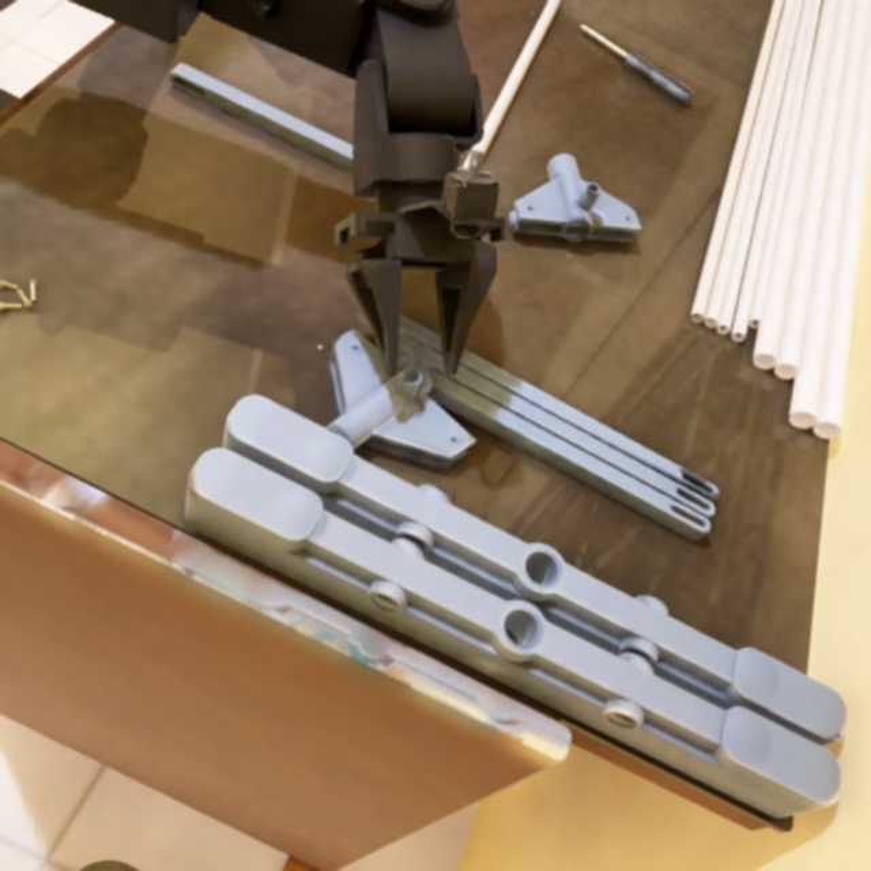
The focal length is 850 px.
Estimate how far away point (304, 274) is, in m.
0.660
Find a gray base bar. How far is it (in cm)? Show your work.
Location: (633, 698)
Edges: (189, 479), (836, 800)
Size in the image = √((836 - 189)² + (800 - 479)²) = 722 px
Real size ≈ 42.6 cm
Depth = focal length · real size / size in the image = 850 · 42.6 / 722 = 50.2 cm
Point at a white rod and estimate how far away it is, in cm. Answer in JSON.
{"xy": [698, 302], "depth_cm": 75.8}
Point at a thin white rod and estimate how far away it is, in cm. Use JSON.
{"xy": [764, 147], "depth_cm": 91.8}
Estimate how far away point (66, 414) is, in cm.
54.4
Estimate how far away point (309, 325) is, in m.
0.636
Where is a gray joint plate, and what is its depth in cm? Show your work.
Location: (355, 373)
Edges: (330, 375), (466, 453)
Size in the image = √((466 - 330)² + (453 - 375)²) = 157 px
Real size ≈ 11.3 cm
Depth = focal length · real size / size in the image = 850 · 11.3 / 157 = 61.2 cm
